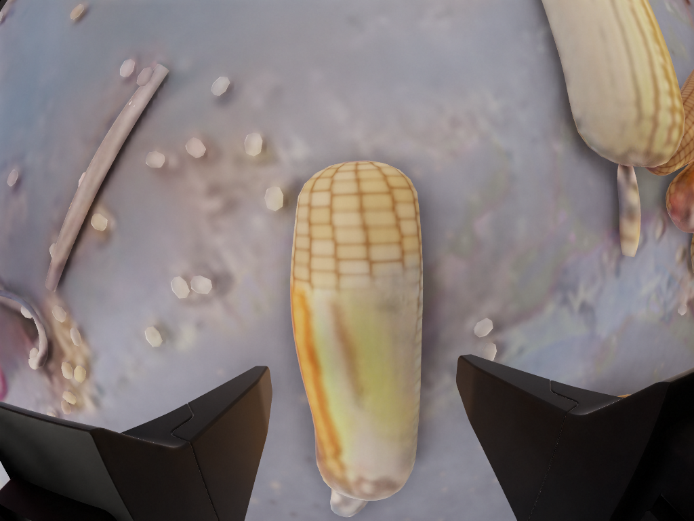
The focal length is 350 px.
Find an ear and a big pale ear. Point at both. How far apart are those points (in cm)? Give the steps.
Ear: at (369, 353), depth ≈ 10.3 cm
Big pale ear: at (619, 76), depth ≈ 9.3 cm
Offset across the image ≈ 13.9 cm
Depth offset = 10.3 - 9.3 = 1.0 cm
Distance = √(offset across the image² + depth offset²) = √(13.9² + 1.0²) = 13.9 cm
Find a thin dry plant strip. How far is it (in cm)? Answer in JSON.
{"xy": [88, 188], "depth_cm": 12.3}
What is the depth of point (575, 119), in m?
0.12
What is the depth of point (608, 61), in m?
0.10
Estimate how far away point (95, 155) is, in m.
0.12
